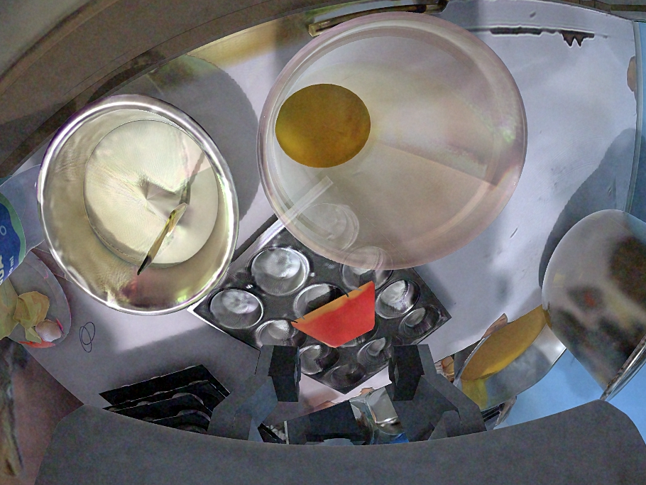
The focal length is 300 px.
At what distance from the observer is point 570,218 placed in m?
0.481

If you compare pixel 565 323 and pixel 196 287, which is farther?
pixel 565 323

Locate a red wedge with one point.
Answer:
(333,324)

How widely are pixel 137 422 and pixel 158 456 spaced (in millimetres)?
16

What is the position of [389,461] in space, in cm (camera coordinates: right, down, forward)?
(1.6, 5.6, 6.2)

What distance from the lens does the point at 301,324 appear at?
0.420 m

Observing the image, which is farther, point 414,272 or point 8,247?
point 414,272

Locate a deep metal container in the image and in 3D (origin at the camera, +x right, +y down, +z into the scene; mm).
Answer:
(608, 320), at (438, 116, 305)

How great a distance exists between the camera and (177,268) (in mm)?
331

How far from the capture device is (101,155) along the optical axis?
0.255 m

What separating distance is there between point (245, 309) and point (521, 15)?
23.23 inches

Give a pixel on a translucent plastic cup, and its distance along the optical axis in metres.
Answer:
(373, 180), 0.253 metres

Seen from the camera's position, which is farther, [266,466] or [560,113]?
[560,113]

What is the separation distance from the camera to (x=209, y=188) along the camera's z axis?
0.303 m

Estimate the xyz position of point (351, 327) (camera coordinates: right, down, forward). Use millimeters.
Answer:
(43, 127, 440)

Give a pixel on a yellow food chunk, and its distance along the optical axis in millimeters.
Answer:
(26, 307), 285 millimeters

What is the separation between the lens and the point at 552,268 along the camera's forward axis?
447 mm

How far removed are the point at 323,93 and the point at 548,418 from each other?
304 mm

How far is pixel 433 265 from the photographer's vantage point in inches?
17.69

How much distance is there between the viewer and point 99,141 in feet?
0.813

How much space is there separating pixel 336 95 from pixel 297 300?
259mm
